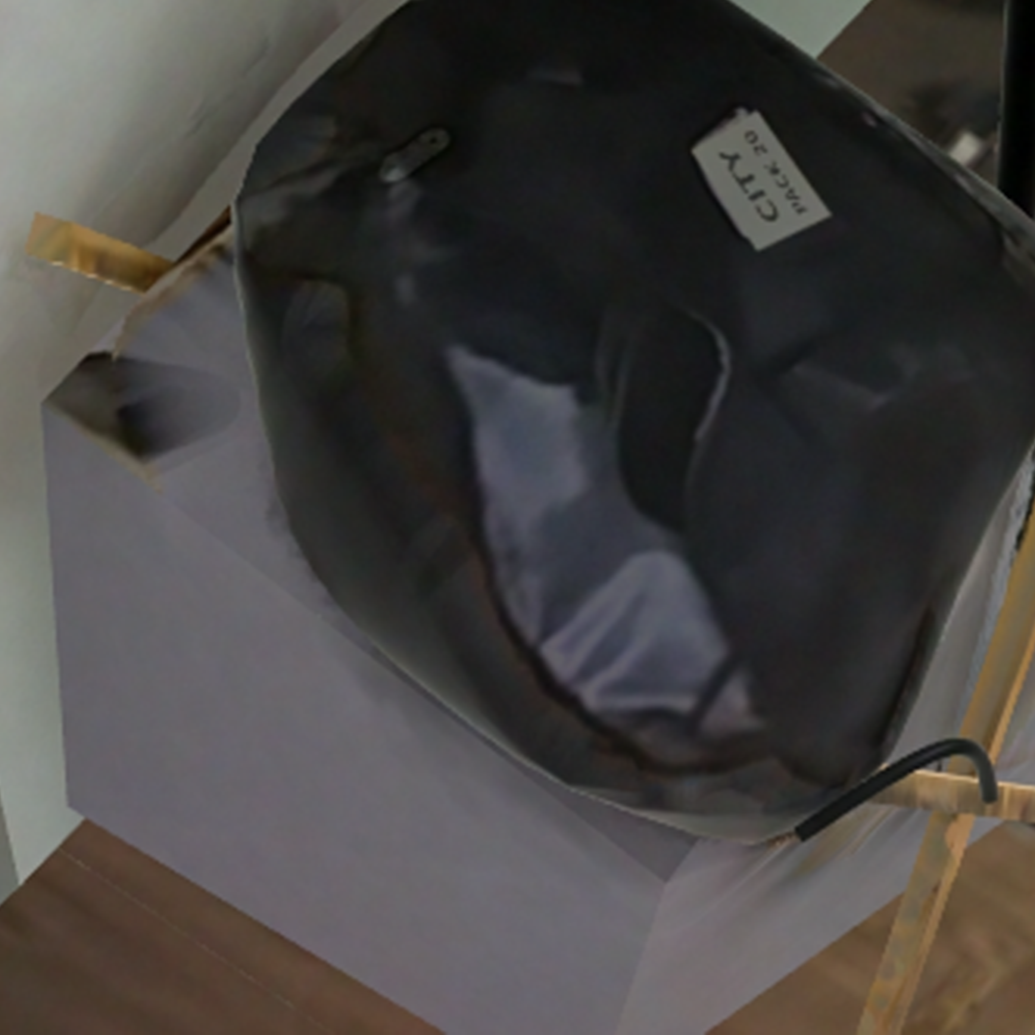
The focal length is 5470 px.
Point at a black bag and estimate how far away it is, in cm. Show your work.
Pixel: (512, 241)
Opposite edges: (271, 126), (953, 613)
Size in pixels = √((953 - 271)² + (613 - 126)²) = 838 px
Real size ≈ 37.3 cm
Depth = focal length × real size / size in pixels = 5470 × 37.3 / 838 = 243.5 cm
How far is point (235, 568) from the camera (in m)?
2.425
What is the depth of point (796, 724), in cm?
227.8
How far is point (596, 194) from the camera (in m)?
2.384
